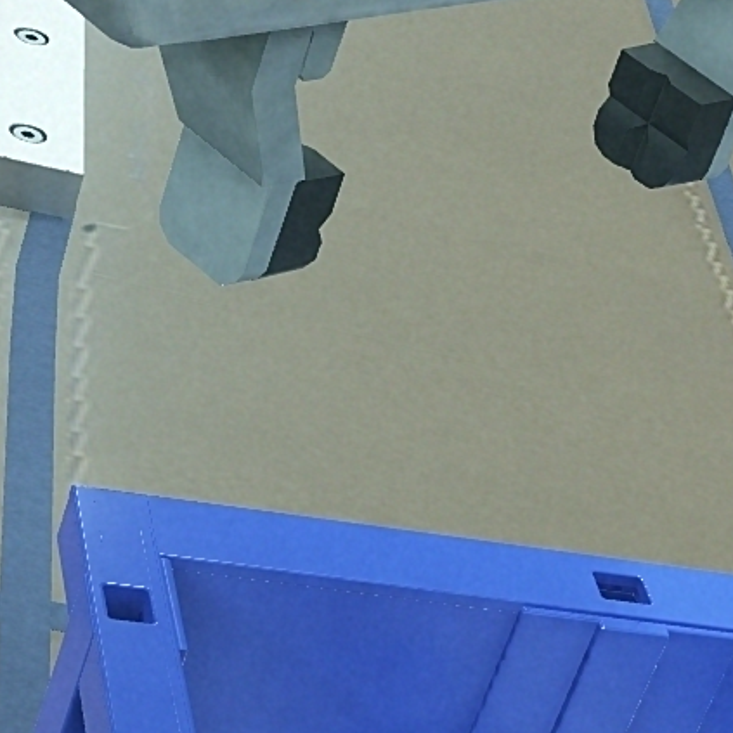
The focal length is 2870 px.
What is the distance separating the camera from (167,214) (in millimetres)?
394

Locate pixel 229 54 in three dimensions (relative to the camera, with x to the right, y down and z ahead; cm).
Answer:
(-1.7, -3.9, 36.3)

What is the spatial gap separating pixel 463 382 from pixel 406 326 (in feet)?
0.097

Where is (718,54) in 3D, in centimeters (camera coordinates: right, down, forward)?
(5.6, -4.9, 45.2)

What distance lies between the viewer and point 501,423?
0.845 meters

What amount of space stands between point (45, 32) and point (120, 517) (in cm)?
45.2

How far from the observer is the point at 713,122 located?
44.9 centimetres

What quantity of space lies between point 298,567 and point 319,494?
0.280m

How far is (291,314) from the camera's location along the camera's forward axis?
2.826ft

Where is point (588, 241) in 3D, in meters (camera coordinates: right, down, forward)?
(0.074, -0.042, 0.959)

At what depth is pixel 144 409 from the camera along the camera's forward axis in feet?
2.607

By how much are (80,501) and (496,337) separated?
39.6 cm

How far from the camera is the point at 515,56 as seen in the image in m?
1.067

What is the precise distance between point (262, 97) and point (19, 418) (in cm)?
41.8

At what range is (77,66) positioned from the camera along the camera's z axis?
3.003 ft

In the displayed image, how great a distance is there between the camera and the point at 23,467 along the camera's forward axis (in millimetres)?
754

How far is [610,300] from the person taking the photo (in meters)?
0.929

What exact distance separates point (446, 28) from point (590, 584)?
0.566 metres
